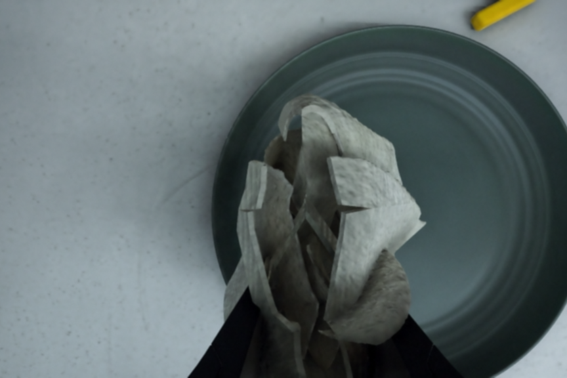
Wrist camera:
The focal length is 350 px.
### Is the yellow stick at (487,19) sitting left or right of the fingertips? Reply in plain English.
Relative to my fingers, the yellow stick at (487,19) is on my right.

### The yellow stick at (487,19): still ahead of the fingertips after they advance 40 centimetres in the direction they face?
No

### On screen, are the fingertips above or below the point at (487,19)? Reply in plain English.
The fingertips appear below the point at (487,19) in the image.

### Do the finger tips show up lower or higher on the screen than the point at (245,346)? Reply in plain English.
The finger tips are higher in the image.

